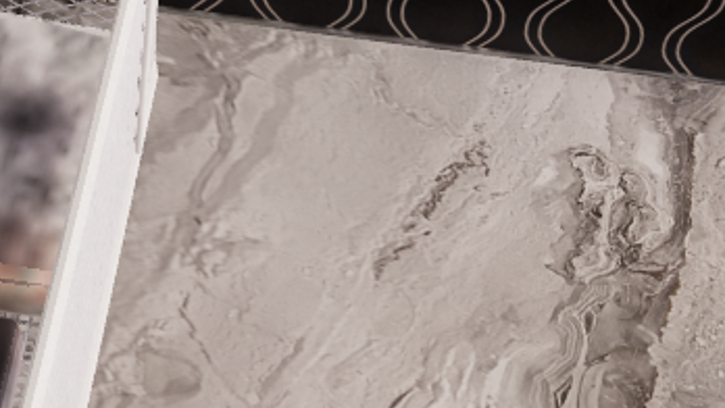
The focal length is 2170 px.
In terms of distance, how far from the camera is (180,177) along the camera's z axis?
3.693ft

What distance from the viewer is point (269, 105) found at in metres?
1.175

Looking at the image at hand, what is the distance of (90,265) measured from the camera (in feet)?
1.899

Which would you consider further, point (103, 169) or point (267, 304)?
point (267, 304)

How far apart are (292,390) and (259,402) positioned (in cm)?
1.8

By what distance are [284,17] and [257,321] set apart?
0.300 meters

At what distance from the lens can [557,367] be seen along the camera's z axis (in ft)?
3.469

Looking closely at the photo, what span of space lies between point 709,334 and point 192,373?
26.0cm

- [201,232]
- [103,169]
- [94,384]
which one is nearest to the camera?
[103,169]

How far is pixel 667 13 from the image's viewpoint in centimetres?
127.4

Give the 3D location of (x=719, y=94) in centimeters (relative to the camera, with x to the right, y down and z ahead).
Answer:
(19.9, -6.1, 122.2)

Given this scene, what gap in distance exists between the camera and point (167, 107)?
116.5 cm

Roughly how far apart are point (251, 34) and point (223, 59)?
28 mm

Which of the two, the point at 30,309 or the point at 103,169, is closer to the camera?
the point at 103,169

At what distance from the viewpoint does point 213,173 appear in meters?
1.130

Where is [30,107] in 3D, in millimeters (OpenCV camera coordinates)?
(-101, -29, 656)

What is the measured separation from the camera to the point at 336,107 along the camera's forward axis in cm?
117.9

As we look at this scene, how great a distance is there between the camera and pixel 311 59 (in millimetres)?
1206

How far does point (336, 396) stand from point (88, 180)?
0.513 m

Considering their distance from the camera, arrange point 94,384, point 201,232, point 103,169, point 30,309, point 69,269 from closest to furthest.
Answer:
point 69,269 < point 103,169 < point 30,309 < point 94,384 < point 201,232

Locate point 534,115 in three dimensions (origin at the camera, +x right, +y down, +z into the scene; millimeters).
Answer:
(94, -48, 1192)

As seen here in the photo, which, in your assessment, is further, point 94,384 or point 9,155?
point 94,384

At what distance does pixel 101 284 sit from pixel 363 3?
2.245 feet
